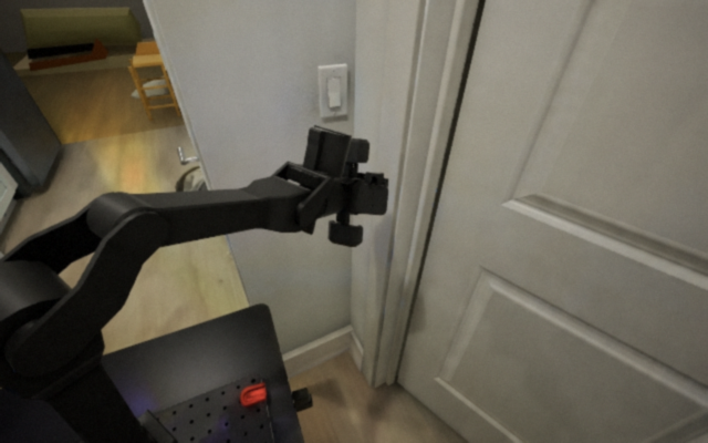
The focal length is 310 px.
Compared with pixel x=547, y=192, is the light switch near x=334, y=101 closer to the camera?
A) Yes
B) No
B
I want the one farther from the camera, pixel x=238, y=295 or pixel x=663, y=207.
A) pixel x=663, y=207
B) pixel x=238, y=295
B
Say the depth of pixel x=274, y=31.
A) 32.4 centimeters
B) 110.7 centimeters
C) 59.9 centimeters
C
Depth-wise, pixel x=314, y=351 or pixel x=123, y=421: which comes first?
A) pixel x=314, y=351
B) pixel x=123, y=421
B
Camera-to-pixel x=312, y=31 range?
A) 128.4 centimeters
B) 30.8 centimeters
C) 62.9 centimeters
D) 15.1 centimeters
C
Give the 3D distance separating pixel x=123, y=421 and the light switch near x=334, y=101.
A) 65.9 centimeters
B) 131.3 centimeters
A
